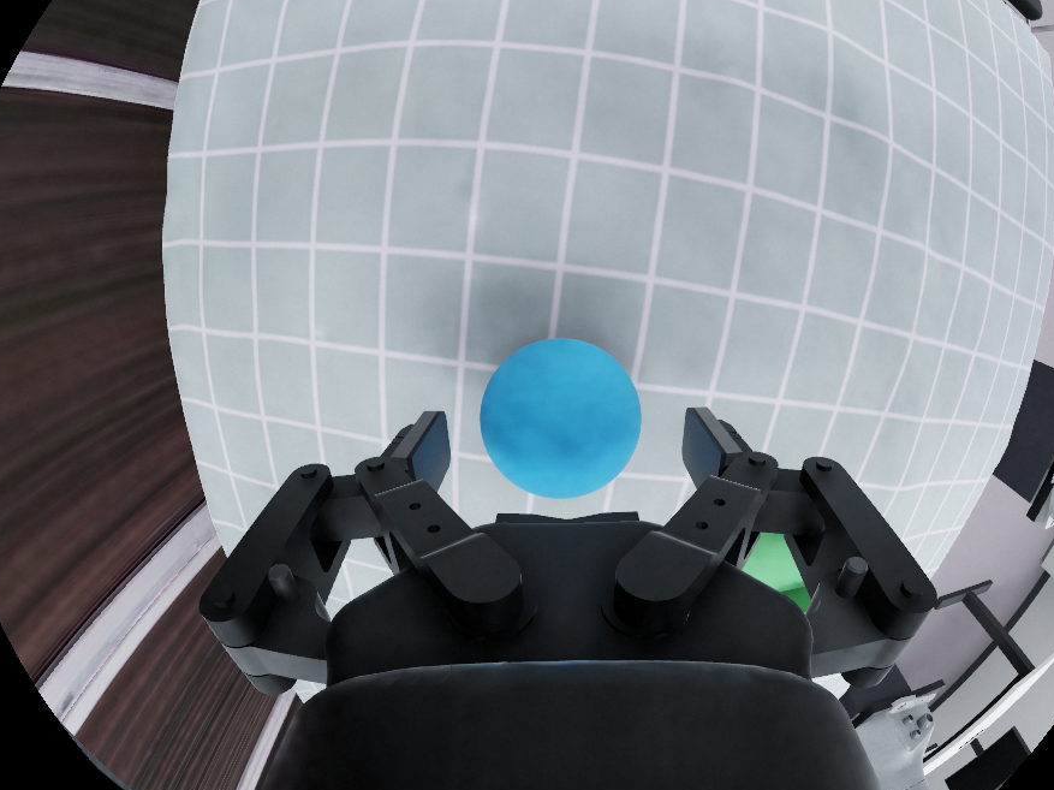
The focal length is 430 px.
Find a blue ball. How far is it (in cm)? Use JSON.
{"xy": [558, 433], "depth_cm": 13.0}
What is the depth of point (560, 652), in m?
0.05
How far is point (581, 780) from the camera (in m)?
0.02
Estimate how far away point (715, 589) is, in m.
0.06
